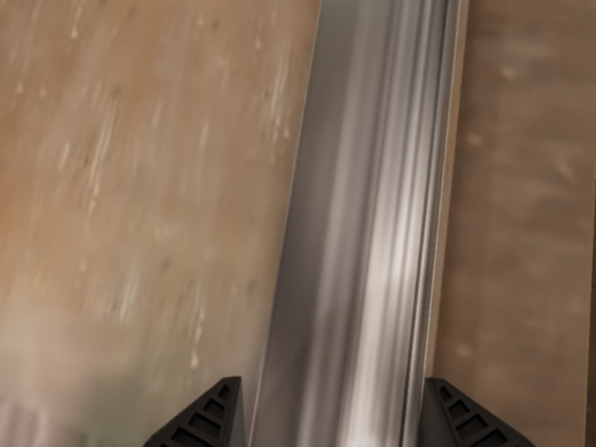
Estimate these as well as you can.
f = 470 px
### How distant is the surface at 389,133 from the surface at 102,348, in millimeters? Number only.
111

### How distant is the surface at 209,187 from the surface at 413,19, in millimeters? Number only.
84

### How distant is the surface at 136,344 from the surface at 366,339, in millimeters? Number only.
76

